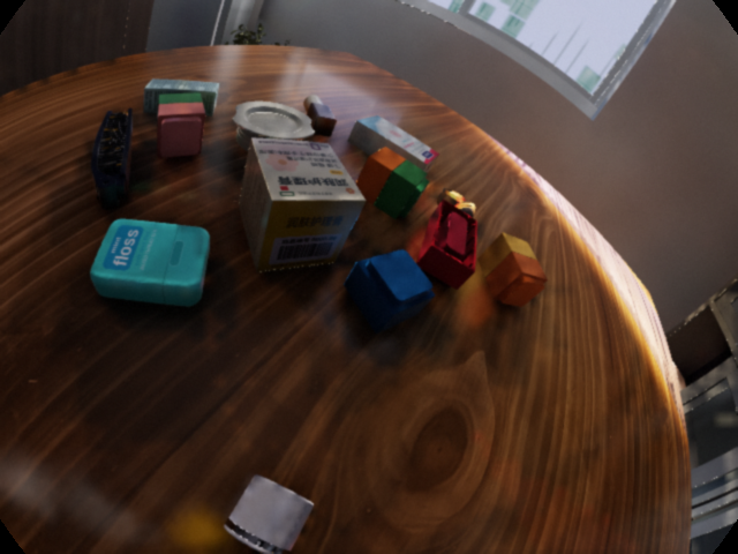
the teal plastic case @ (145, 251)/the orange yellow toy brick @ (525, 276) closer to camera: The teal plastic case
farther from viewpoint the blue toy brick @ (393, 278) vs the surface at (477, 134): The surface at (477, 134)
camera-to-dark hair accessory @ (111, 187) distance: 0.112 m
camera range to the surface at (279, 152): 0.131 m
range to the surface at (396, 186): 0.199 m
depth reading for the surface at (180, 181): 0.154 m
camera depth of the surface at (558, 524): 0.109 m
